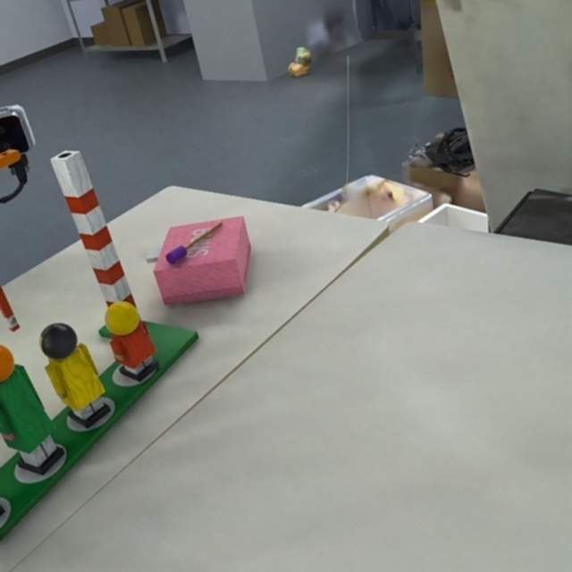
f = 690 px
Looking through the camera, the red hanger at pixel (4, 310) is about 69 centimeters away.
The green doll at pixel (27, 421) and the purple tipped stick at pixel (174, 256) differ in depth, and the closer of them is the green doll.
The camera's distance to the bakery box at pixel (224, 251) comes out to 75 centimeters.
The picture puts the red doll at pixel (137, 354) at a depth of 64 centimeters.
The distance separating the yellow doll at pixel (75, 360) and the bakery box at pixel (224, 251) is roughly 23 centimeters.
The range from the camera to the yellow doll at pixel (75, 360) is 58 centimeters.
